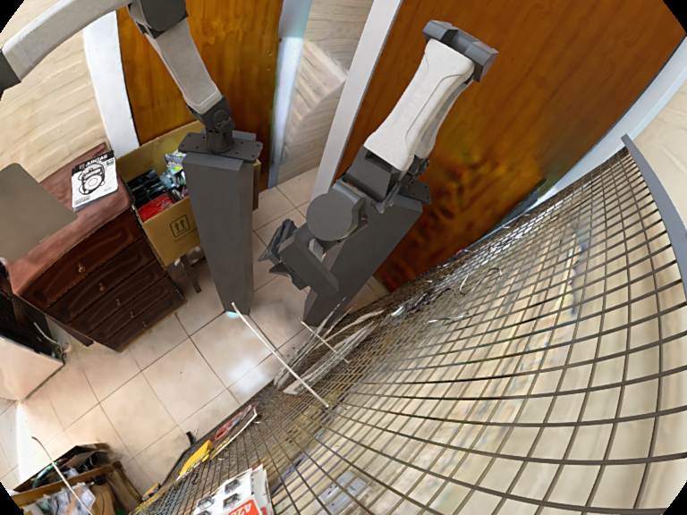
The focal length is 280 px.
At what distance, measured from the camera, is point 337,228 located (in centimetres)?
33.0

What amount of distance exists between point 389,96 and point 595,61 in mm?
779

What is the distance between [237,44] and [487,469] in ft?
4.330

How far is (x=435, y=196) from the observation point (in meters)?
1.112

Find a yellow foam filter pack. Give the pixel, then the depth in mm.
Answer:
(205,450), 591 mm

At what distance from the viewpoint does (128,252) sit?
76.0 centimetres

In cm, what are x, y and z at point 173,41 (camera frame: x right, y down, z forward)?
(-25.4, -32.2, 27.9)

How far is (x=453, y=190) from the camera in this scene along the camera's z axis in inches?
40.59

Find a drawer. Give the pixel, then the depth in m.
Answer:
[123, 236], 0.701 m

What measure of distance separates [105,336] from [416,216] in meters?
1.335

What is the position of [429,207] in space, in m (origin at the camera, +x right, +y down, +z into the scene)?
(0.371, -0.213, 1.165)

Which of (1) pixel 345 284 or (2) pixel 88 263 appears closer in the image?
(2) pixel 88 263

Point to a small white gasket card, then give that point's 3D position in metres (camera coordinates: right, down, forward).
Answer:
(101,183), at (-0.752, -0.229, 0.630)

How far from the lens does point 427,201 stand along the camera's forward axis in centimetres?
66.5

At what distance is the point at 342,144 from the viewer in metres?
1.317

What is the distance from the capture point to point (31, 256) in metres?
0.463

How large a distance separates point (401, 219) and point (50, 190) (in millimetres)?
1145

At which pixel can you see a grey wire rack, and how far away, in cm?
(640,162), 21.4 cm

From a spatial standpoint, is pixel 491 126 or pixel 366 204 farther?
pixel 491 126

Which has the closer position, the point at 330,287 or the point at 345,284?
the point at 330,287

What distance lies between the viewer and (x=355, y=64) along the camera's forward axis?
0.992 m
